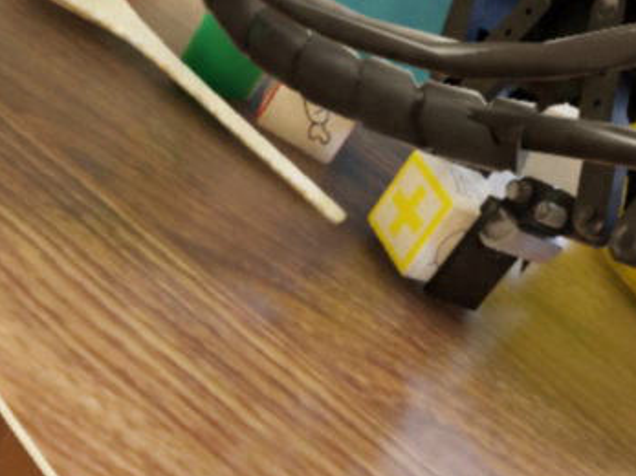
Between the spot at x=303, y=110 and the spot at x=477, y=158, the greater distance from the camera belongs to the spot at x=303, y=110.
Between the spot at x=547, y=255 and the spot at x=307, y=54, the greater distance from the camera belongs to the spot at x=547, y=255.
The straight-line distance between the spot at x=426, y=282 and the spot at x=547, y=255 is 4 cm.
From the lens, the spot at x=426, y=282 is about 36 cm away.
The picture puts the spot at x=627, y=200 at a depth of 33 cm.
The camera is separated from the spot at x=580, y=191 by 32 cm.
